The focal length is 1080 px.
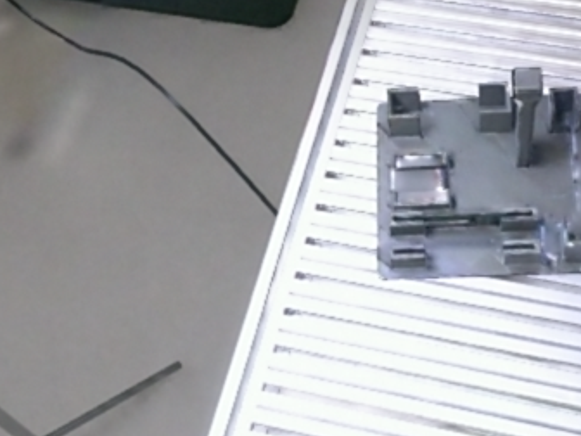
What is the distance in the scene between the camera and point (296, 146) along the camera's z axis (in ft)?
7.010

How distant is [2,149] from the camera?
224.1cm

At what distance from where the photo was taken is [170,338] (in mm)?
1984

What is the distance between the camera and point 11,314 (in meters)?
2.059

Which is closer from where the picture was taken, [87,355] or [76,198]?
[87,355]

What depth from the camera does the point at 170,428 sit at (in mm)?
1903

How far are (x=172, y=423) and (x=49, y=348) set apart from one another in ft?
0.932

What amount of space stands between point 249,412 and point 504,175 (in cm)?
35.1

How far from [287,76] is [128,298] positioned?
559 mm

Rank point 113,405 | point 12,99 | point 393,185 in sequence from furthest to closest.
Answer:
point 12,99
point 113,405
point 393,185

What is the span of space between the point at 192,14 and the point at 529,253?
142.0cm

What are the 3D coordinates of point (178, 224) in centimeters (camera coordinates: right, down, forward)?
(-21.4, 1.2, 209.5)

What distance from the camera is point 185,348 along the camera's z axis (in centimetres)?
197.0

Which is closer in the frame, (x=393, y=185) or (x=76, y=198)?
(x=393, y=185)

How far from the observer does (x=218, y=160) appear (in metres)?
2.149

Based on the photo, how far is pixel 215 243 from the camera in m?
2.063

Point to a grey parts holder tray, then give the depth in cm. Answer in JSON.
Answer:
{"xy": [472, 165], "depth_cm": 111.1}

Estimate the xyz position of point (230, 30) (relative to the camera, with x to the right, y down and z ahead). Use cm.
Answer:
(-12.5, -39.5, 229.7)
